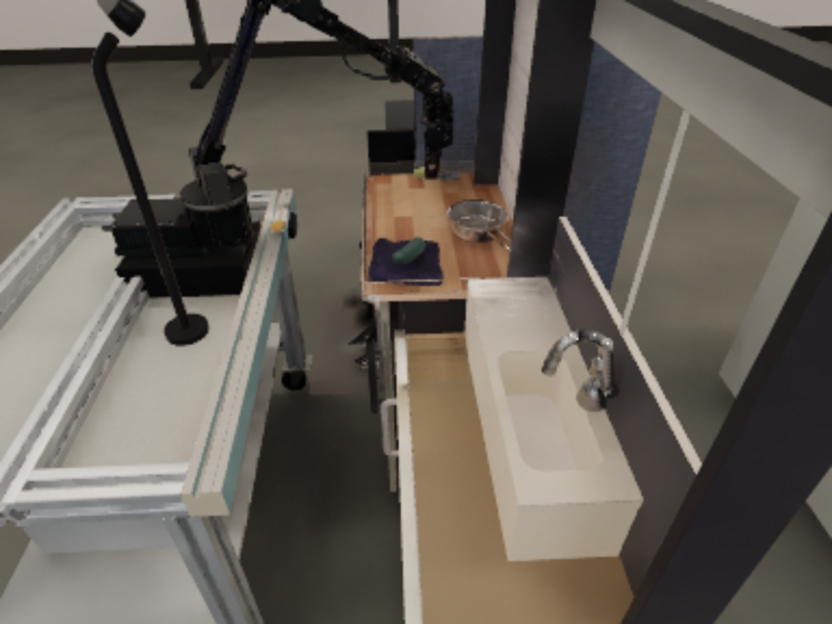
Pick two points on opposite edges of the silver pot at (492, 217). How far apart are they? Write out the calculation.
Actual size ≈ 9.5 cm
Opposite edges: (448, 216), (504, 226)
Apparent size = √((504 - 448)² + (226 - 216)²) = 57 px
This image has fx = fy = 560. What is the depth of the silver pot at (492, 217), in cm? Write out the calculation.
Depth = focal length × actual size / apparent size = 560 × 9.5 / 57 = 93.3 cm
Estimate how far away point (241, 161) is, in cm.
244.9
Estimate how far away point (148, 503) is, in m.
0.547
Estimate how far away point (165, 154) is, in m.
2.522
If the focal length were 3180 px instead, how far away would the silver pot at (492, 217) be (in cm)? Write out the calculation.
Depth = focal length × actual size / apparent size = 3180 × 9.5 / 57 = 530.0 cm
